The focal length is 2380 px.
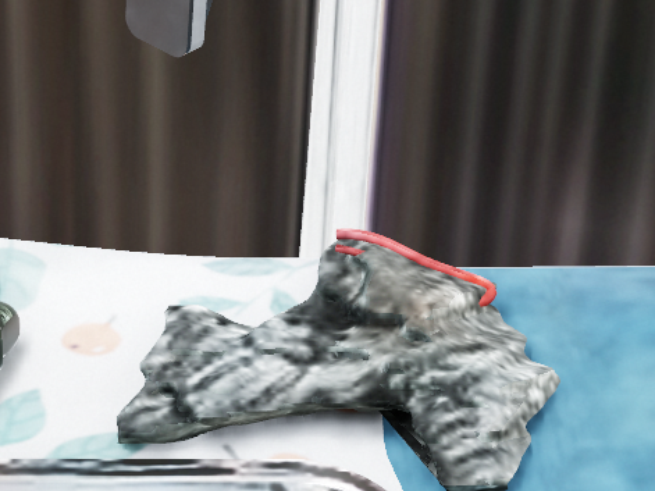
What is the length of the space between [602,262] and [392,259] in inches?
13.08

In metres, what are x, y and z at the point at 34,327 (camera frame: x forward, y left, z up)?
(0.876, 0.108, -0.030)

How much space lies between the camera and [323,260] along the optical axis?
2.923 feet

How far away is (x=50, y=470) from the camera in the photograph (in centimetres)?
78.8

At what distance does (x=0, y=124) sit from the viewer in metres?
1.114

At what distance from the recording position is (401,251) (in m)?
0.890

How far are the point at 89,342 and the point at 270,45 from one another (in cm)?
32.6

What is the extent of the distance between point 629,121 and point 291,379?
1.199ft

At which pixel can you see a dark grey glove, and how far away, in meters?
(469,379), 0.834 meters

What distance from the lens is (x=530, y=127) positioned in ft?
3.833

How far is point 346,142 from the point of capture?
3.924ft

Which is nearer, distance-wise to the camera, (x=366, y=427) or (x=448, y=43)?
(x=366, y=427)

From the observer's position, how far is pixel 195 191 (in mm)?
1191

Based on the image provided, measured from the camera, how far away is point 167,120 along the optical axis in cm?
115.9

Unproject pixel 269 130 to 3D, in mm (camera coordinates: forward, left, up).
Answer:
(1192, 29, 58)

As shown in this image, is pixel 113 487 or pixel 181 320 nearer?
pixel 113 487

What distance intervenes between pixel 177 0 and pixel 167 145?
552 mm

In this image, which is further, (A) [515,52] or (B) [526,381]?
(A) [515,52]
